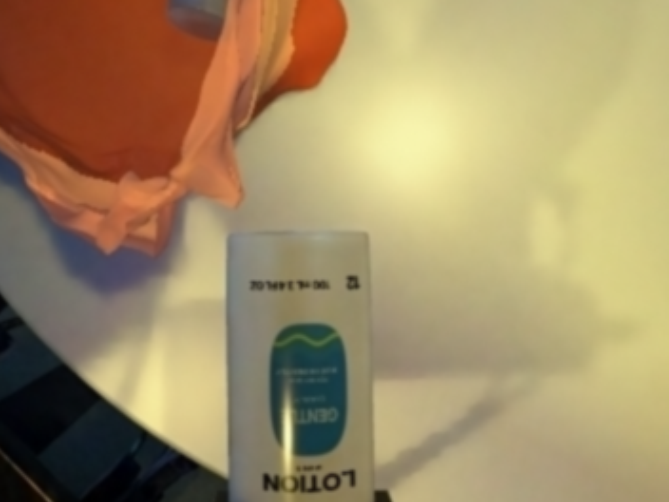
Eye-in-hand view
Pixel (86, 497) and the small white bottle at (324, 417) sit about 0.37 meters from each other.
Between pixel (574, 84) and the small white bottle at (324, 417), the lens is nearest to the small white bottle at (324, 417).
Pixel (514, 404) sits 0.33 meters from the camera.
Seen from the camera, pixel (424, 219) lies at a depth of 0.32 meters.
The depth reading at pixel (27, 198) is 0.29 meters.
